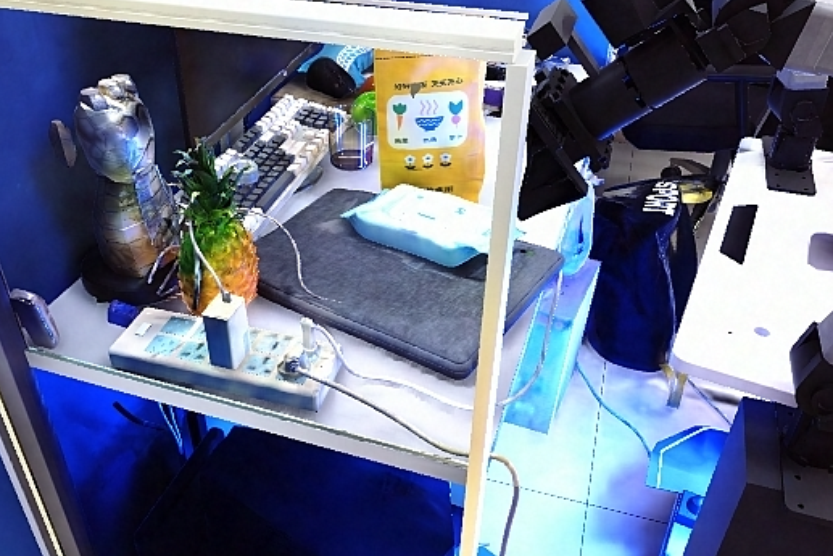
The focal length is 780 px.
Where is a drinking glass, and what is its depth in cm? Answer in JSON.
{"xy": [355, 147], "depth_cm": 128.4}
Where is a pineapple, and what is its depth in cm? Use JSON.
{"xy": [232, 263], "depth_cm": 94.0}
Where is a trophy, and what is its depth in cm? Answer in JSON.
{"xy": [123, 245], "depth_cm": 98.1}
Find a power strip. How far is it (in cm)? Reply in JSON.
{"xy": [182, 339], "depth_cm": 91.7}
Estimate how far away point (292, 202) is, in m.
1.234
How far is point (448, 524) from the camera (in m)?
1.070
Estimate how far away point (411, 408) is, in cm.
86.1
